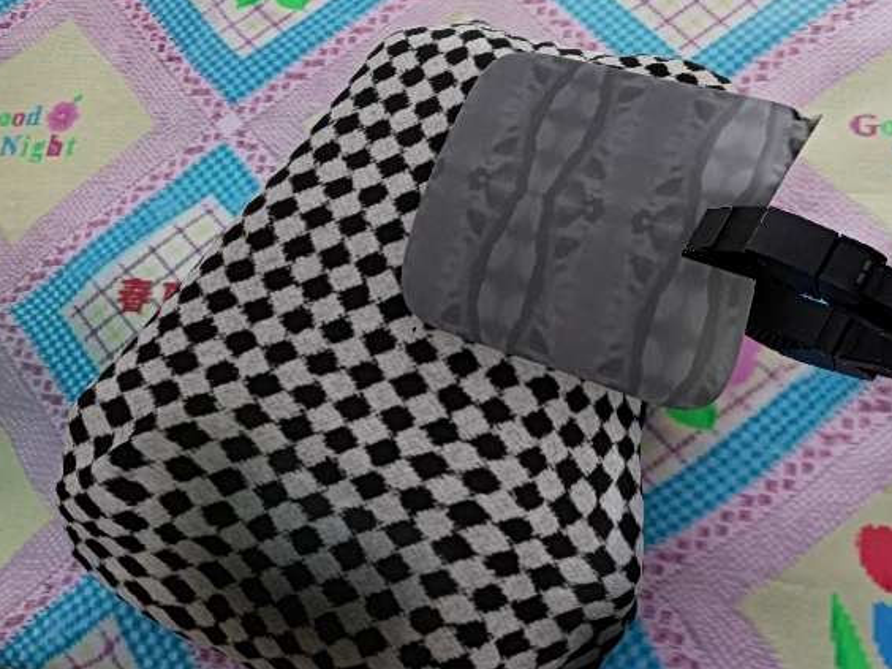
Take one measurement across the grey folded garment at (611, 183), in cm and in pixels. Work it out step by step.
Real span ~ 16.7 cm
Edges: (549, 366), (649, 76)
Span in pixels = sqrt((649 - 549)**2 + (366 - 76)**2) = 307 px
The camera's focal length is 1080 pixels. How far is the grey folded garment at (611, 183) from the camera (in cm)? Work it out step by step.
Depth = focal length * real span / span in pixels = 1080 * 16.7 / 307 = 58.7 cm
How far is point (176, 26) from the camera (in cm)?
89.3
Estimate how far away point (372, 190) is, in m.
0.627
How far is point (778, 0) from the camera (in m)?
0.783
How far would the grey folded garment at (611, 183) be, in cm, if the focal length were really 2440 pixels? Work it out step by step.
Depth = focal length * real span / span in pixels = 2440 * 16.7 / 307 = 132.7 cm
